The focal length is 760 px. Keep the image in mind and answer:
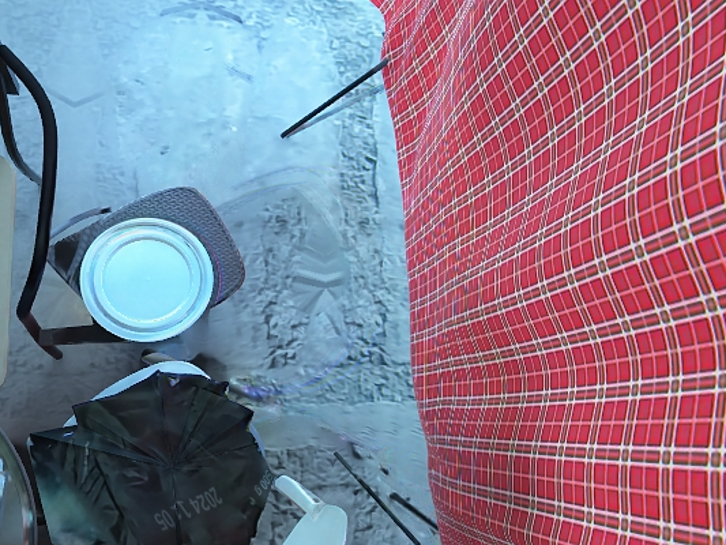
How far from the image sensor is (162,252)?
5.094 feet

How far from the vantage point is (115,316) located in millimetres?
1493

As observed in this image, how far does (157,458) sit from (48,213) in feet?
1.629

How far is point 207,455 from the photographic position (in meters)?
1.475

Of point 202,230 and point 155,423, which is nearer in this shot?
point 155,423

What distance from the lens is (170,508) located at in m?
1.452

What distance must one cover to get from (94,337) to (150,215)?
0.267 meters

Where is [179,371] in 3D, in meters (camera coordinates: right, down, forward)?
(-0.366, 0.196, 1.523)

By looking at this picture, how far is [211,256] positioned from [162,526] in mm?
534

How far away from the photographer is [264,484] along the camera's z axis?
4.922 feet

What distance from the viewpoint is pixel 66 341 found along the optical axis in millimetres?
1494

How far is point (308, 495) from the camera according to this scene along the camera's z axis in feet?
4.456

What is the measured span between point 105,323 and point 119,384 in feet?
0.406

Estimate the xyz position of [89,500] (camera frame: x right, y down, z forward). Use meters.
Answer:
(-0.507, 0.422, 1.422)

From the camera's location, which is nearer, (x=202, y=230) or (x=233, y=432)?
(x=233, y=432)

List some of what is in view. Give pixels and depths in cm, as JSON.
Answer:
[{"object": "grey woven stool", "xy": [192, 210], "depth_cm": 159.8}, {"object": "round white lid", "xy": [119, 278], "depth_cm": 152.0}, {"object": "white chair", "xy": [331, 529], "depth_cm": 129.0}]

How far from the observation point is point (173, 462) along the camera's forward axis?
145.9cm
